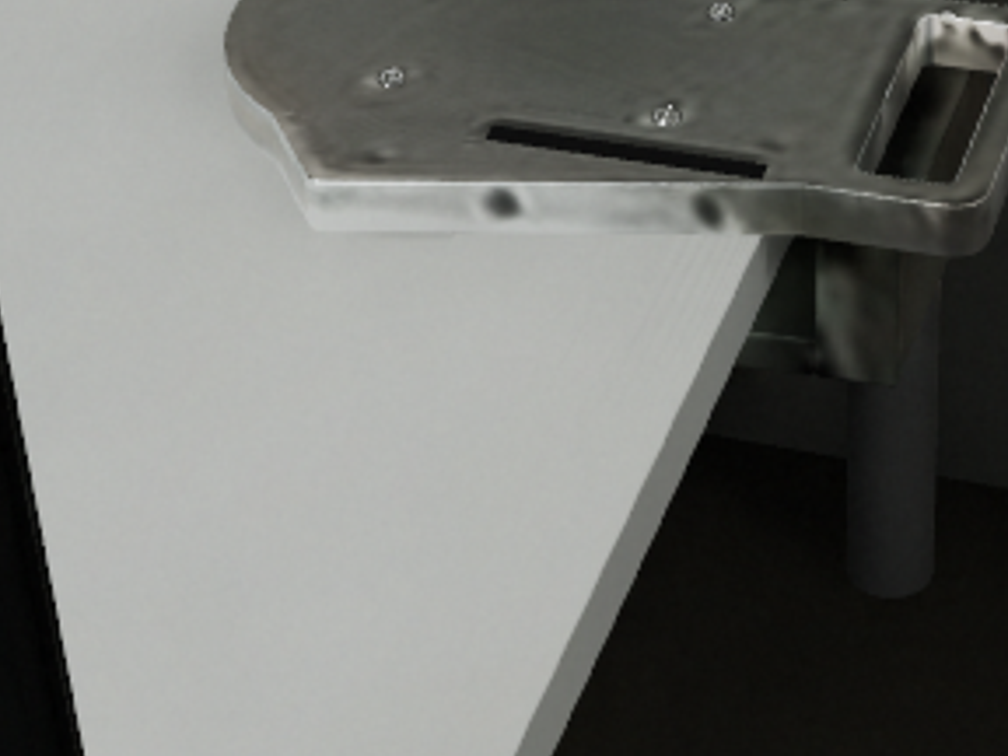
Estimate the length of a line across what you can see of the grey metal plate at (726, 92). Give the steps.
Actual size ≈ 27.7 cm
Edge pixels: (224, 43), (995, 223)
Size in the image = √((995 - 224)² + (223 - 43)²) = 792 px
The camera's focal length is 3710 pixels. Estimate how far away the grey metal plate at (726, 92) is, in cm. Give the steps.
Depth = focal length · actual size / size in the image = 3710 · 27.7 / 792 = 129.8 cm
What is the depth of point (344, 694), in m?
1.04
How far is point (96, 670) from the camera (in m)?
1.06
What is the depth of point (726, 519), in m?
2.11
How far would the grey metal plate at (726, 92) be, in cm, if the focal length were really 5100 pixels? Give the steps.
Depth = focal length · actual size / size in the image = 5100 · 27.7 / 792 = 178.4 cm
